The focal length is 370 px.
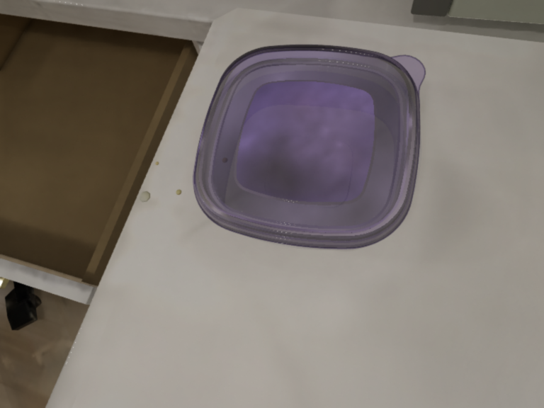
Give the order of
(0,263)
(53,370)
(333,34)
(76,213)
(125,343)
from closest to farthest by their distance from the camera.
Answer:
(125,343), (333,34), (0,263), (76,213), (53,370)

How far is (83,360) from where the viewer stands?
314mm

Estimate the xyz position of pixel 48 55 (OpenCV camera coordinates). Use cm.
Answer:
(-44.1, -29.3, 73.2)

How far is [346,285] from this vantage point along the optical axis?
306mm

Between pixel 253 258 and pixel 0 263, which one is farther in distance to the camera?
pixel 0 263

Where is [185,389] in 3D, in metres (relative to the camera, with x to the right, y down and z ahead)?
(-0.069, 0.148, 0.296)

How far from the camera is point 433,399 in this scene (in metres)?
0.27

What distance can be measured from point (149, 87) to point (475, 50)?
20.61 inches

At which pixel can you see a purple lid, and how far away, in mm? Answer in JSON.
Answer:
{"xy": [276, 133], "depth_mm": 293}

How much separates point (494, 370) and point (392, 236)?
120mm

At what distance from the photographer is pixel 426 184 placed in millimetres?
326

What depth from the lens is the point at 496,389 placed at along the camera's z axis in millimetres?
267

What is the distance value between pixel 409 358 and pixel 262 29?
0.36m

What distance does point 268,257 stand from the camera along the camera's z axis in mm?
323

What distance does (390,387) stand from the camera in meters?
0.28

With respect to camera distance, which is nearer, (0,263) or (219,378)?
(219,378)

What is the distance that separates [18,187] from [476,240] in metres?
0.69

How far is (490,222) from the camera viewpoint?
1.010ft
